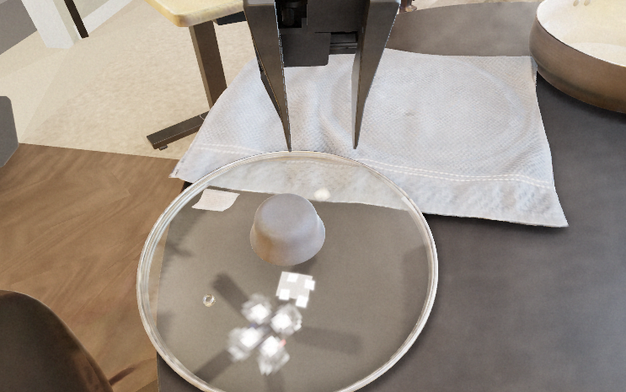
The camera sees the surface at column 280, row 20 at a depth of 12.5 inches.
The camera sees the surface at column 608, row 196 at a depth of 16.1 inches.
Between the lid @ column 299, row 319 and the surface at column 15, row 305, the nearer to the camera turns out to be the lid @ column 299, row 319.
